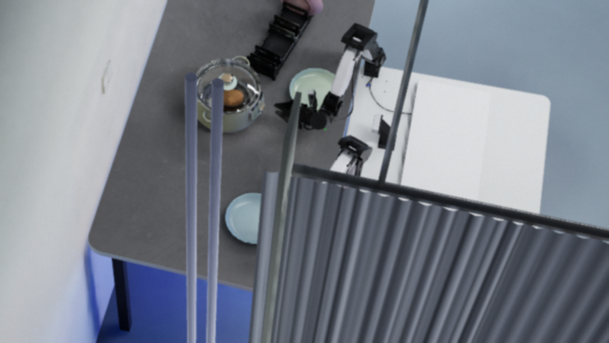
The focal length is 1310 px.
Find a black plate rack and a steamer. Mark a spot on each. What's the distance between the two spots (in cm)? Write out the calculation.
Black plate rack: at (289, 31), depth ≈ 484.2 cm
Steamer: at (229, 120), depth ≈ 458.6 cm
Gap across the image ≈ 39.8 cm
Depth gap = 484.2 − 458.6 = 25.6 cm
Straight-line distance = √(gap across the image² + depth gap²) = √(39.8² + 25.6²) = 47.3 cm
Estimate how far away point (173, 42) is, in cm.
487.1
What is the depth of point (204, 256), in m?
4.41
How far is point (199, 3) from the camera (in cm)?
497.6
